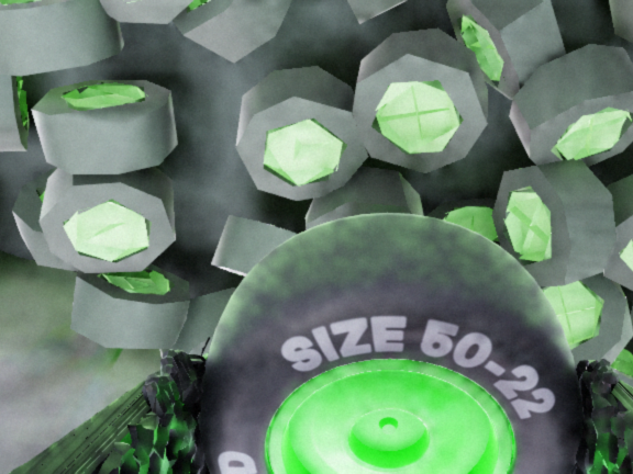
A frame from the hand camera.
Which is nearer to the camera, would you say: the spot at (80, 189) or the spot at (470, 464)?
spot at (470, 464)

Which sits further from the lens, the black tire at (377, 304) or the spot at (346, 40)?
spot at (346, 40)

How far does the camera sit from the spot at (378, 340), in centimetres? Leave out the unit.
8.5

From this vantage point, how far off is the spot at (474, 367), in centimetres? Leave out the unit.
8.6

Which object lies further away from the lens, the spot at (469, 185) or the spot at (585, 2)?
spot at (469, 185)

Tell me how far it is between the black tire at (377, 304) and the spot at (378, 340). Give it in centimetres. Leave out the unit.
0.4

